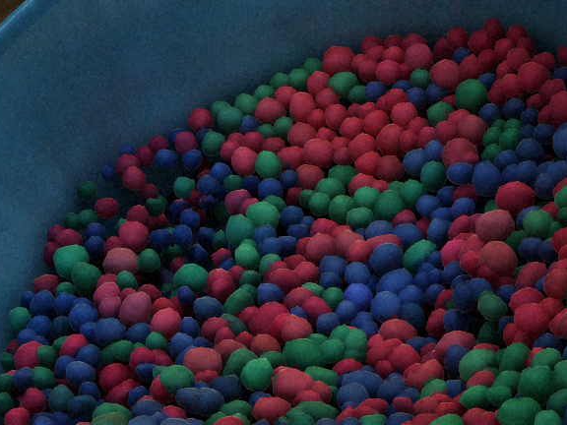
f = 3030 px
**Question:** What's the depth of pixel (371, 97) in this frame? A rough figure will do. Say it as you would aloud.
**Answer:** sixty-two centimetres

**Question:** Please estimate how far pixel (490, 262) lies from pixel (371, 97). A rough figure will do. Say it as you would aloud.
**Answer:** six centimetres

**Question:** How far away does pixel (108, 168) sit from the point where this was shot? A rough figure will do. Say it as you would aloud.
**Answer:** sixty-three centimetres

